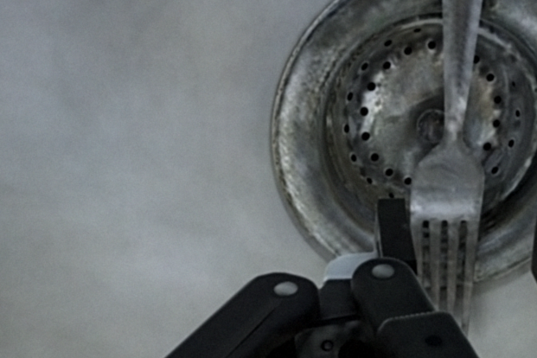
Relative to my fingers, point (174,47) is on my left.
Going by the hand-eye camera, the hand must shift toward point (174,47) up.
